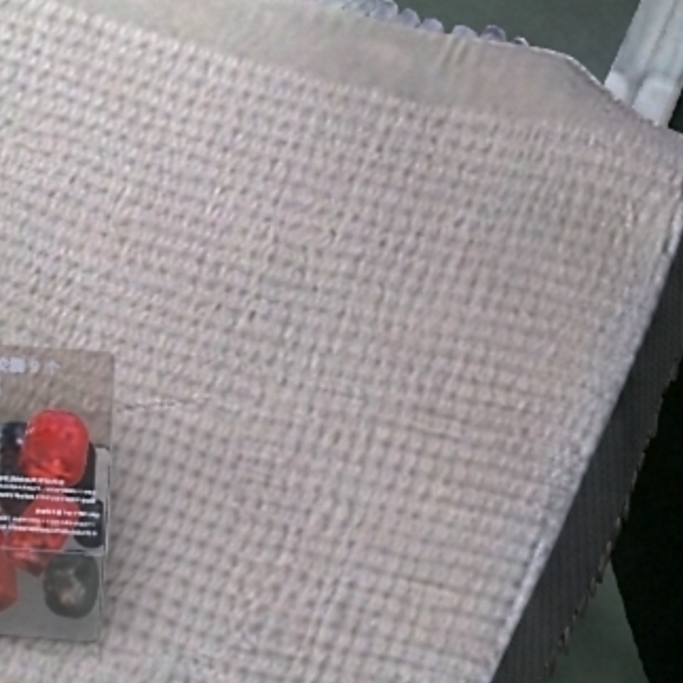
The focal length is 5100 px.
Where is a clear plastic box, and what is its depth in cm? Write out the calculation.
Pixel: (45, 536)
Edge pixels: (8, 633), (27, 347)
Span in the image = sqrt((27 - 8)**2 + (633 - 347)**2) = 287 px
Actual span ~ 13.0 cm
Depth = focal length * actual span / span in the image = 5100 * 13.0 / 287 = 231.0 cm
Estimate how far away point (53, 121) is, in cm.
249.1
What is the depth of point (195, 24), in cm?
253.2
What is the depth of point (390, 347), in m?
2.43
